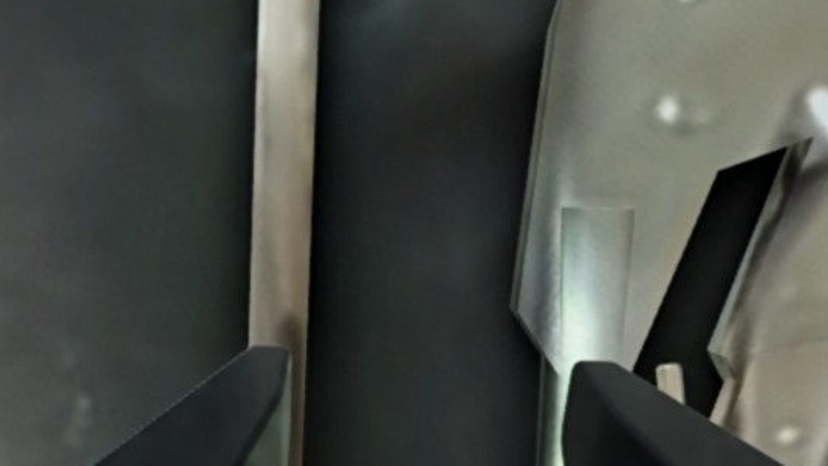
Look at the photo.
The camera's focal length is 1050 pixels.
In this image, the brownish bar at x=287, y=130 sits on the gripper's left.
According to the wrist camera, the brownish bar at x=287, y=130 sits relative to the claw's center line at 0.3 inches up.
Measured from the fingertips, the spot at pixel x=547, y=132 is 3.2 inches away.
